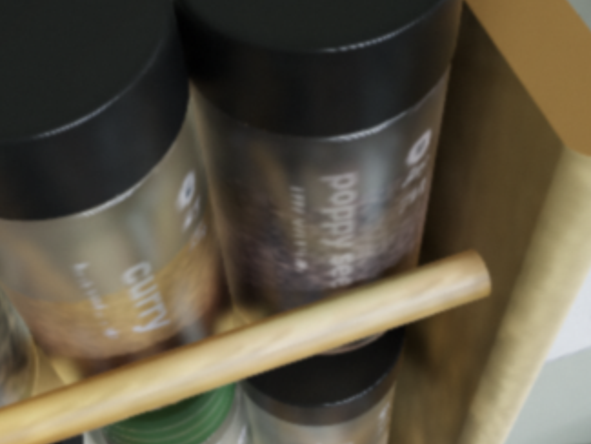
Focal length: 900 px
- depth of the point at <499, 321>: 19 cm.
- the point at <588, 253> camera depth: 16 cm.
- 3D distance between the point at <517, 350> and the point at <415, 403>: 9 cm.
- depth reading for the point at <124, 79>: 12 cm.
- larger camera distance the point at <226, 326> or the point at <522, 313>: The point at <226, 326>.
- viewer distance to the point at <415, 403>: 28 cm.
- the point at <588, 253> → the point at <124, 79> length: 8 cm.
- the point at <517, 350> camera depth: 19 cm.
